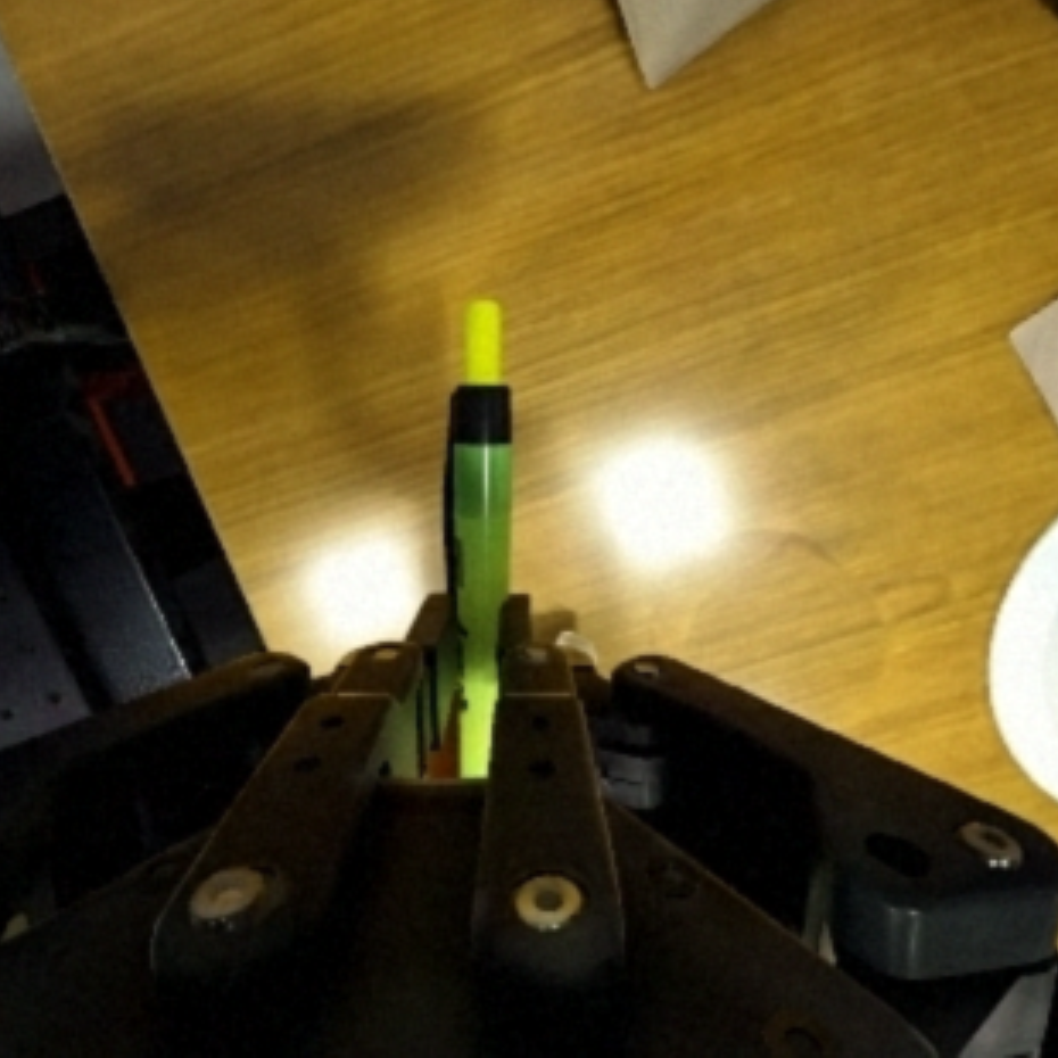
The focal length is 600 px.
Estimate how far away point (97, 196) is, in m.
0.247
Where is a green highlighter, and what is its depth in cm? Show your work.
Location: (479, 544)
Endpoints: (444, 539), (511, 539)
Size in pixels = 511 - 444 = 67 px
Real size ≈ 1.6 cm
Distance = focal length · real size / size in pixels = 600 · 1.6 / 67 = 14.3 cm
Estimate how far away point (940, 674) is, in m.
0.281
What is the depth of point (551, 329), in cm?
25.4
